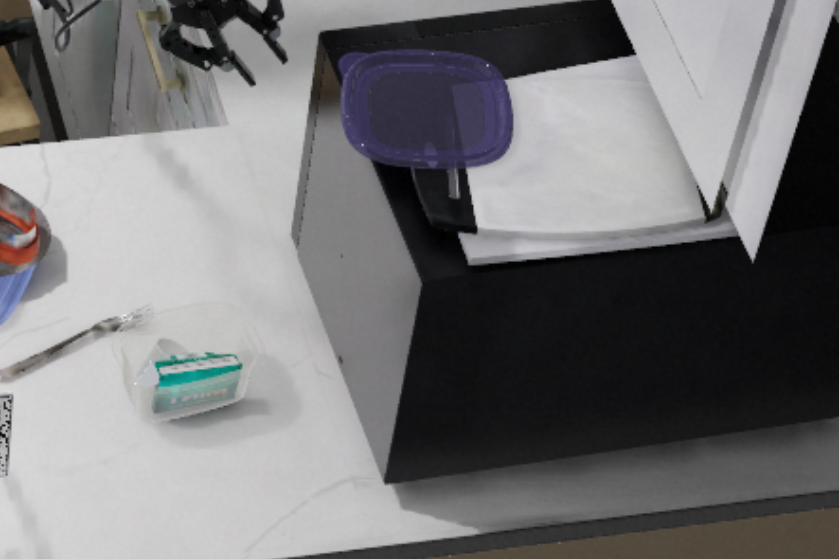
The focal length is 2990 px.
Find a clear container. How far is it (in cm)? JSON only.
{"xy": [213, 332], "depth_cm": 324.1}
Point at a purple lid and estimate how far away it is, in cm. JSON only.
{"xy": [457, 105], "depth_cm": 302.3}
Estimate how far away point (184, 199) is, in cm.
341.2
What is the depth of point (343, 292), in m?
3.17
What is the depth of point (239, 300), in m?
3.32
